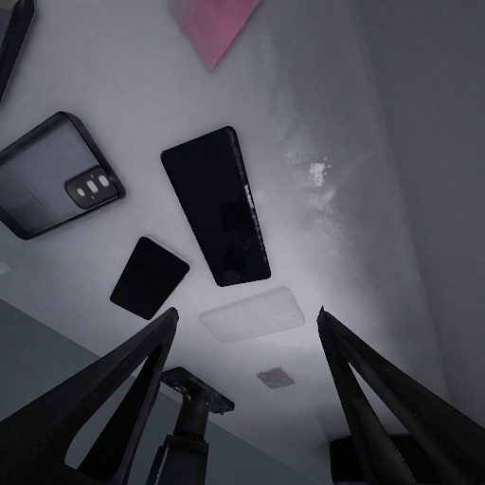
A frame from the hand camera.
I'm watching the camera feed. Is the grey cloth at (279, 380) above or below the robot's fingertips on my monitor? below
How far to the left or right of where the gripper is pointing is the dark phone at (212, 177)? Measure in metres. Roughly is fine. left: 0.04 metres
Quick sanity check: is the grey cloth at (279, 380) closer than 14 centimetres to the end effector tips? no
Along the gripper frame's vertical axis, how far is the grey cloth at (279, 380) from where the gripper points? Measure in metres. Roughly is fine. down: 0.29 metres
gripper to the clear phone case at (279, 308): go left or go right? right
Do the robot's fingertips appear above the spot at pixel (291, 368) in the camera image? yes
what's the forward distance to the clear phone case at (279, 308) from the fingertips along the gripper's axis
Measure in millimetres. approximately 84 millimetres
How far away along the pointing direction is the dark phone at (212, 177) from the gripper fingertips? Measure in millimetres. approximately 83 millimetres
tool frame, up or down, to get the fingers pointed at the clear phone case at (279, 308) down
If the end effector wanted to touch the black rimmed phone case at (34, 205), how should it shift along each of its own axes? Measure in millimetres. left: 253 millimetres, up: 50 millimetres, forward: 94 millimetres
